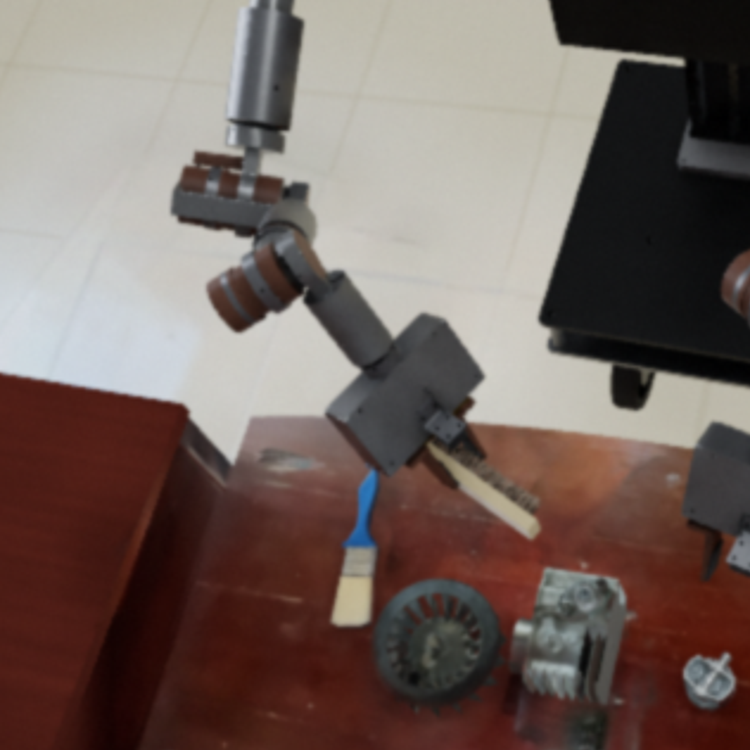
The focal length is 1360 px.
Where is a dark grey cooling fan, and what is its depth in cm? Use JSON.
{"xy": [435, 679], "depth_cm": 138.1}
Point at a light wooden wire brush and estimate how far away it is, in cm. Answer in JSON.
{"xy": [480, 490], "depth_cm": 139.3}
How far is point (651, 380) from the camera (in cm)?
244.2
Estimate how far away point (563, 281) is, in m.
2.146
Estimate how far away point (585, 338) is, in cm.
220.0
